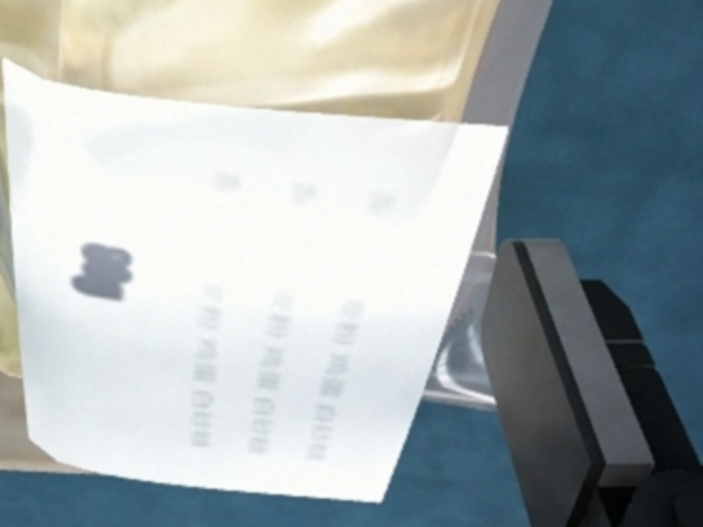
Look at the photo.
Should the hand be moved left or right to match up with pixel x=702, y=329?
Right

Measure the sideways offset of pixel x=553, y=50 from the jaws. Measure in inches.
Right by 2.7 inches

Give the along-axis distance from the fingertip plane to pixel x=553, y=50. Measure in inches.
3.1 inches

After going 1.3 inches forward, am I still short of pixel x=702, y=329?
Yes

